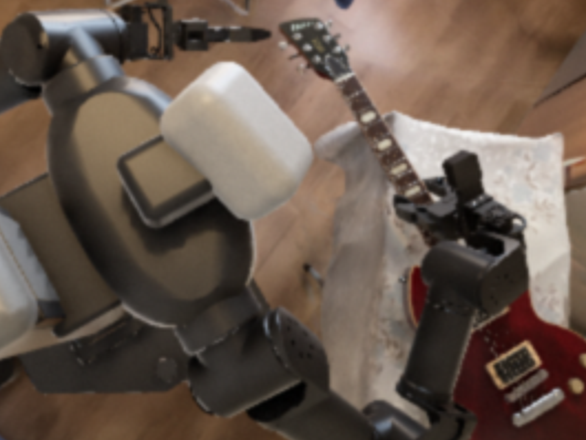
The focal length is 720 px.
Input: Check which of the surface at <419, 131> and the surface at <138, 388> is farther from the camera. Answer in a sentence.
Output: I think the surface at <138, 388>.
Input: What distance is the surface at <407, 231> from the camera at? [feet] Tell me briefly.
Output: Approximately 4 ft.
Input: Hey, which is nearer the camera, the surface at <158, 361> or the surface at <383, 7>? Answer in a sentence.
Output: The closer one is the surface at <158, 361>.
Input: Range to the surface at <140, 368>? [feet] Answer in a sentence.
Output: I'd say 6 ft.
